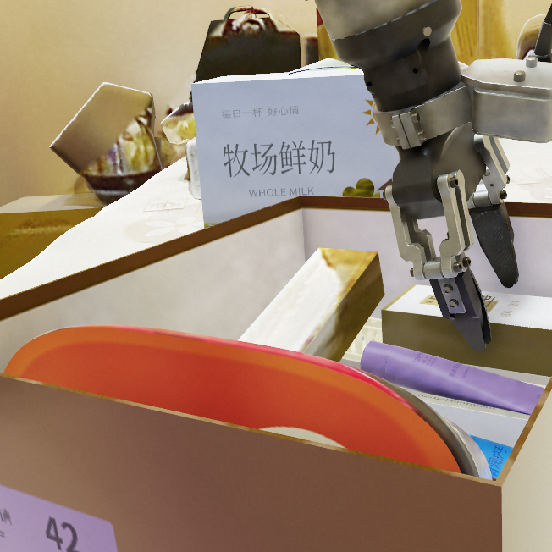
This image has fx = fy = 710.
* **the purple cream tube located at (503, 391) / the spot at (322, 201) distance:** 8.6 inches
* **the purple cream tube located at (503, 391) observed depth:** 14.9 inches
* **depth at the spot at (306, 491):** 7.3 inches
